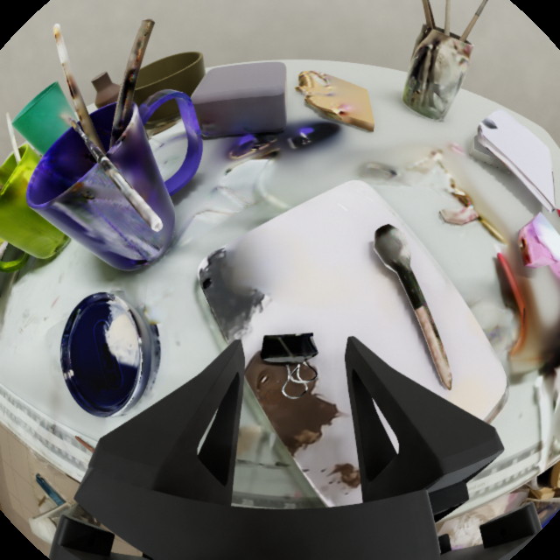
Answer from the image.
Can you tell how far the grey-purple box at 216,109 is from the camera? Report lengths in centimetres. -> 18.3 centimetres.
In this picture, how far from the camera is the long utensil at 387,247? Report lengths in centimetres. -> 13.3 centimetres.
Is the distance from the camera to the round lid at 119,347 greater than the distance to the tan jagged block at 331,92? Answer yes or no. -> No.
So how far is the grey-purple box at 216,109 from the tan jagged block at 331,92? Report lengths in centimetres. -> 14.0 centimetres.
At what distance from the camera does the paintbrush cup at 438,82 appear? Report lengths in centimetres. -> 17.2 centimetres.
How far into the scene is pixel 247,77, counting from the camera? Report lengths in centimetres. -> 17.9 centimetres.
